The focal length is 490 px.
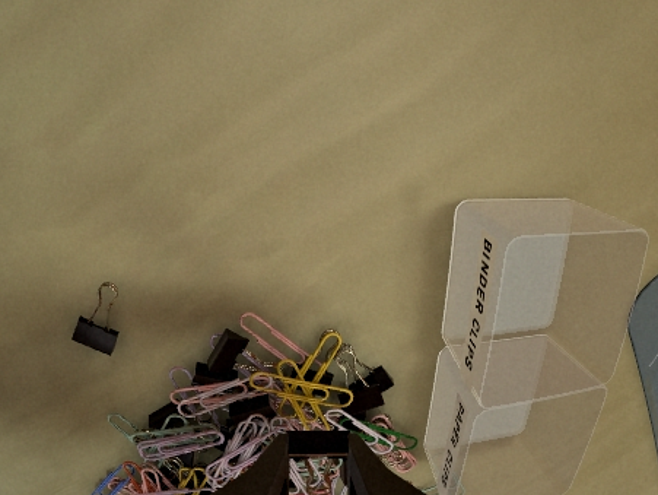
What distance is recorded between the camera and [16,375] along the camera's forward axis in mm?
213

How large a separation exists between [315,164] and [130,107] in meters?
0.08

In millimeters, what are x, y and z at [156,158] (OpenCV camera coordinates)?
(-70, -35, 187)

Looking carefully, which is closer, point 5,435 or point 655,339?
point 5,435

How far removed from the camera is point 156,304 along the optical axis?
20.9 cm

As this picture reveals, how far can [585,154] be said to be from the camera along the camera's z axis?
212 mm

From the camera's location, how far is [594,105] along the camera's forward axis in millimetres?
204

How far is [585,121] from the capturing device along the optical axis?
20.6 centimetres

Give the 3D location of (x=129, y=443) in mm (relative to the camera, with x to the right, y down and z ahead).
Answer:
(-106, 107, 235)

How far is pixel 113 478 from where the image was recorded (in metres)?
0.24

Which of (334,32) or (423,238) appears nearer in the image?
(334,32)

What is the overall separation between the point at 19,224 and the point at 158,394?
0.10 metres

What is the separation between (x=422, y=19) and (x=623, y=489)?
38.3cm

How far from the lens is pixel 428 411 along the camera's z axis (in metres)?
0.25

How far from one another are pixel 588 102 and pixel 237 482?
0.699 feet

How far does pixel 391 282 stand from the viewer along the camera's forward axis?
0.22m
